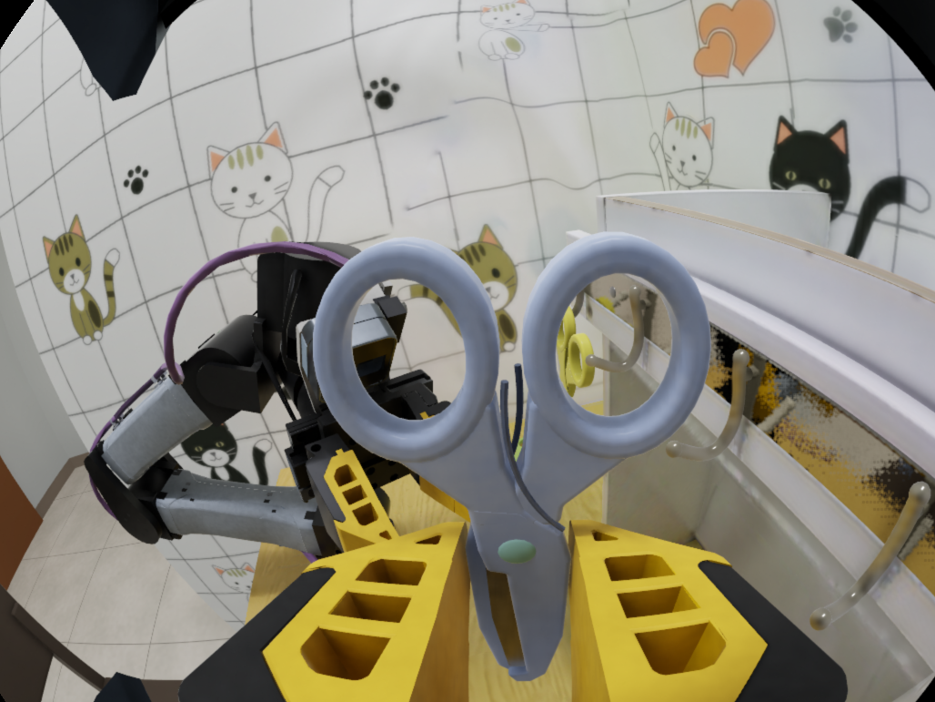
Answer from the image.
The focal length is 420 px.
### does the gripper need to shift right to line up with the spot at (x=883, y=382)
Yes.

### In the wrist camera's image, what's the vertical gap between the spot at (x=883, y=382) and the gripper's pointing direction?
Looking through the wrist camera, the vertical separation between the gripper's forward line and the spot at (x=883, y=382) is 3.3 cm up.

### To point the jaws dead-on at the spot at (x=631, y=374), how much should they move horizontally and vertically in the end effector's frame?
To center the spot at (x=631, y=374) on the tool axis, the gripper moves 8.4 cm right and 5.4 cm down.

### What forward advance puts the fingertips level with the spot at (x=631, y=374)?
The forward offset of the spot at (x=631, y=374) from the gripper's fingertips along the approach axis is 21.4 cm.

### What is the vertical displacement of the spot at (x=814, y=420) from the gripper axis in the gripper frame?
On the wrist cam picture, the spot at (x=814, y=420) is away from where the fingers aim, vertically, by 1.4 cm up.

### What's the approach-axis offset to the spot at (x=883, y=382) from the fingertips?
In the pointing direction, the distance still to close between the jaws and the spot at (x=883, y=382) is 1.0 cm.

